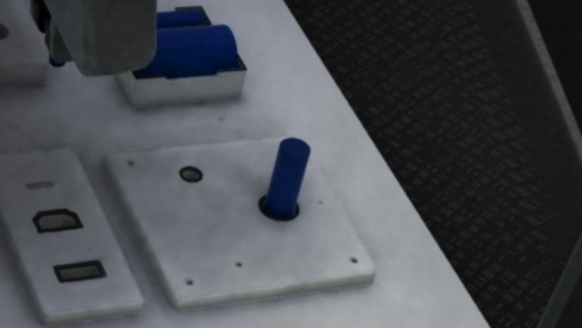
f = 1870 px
<question>I need to know if pixel (x=493, y=58) is closer than 220 centimetres to the camera. True or false?</question>
<answer>True.</answer>
<question>Work out how far pixel (x=53, y=29) is from the blue peg at (x=286, y=201).</question>
<answer>14.7 centimetres.</answer>
<question>depth from camera for the blue peg at (x=286, y=201)</question>
<answer>95.8 centimetres.</answer>
